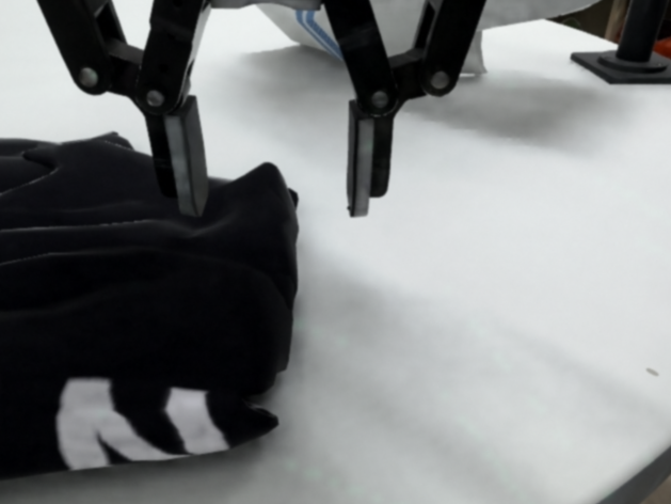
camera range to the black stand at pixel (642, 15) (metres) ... 0.460
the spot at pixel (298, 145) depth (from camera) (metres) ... 0.347
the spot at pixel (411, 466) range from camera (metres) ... 0.164
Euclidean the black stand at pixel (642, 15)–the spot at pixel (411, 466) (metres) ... 0.448
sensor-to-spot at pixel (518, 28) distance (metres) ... 0.619
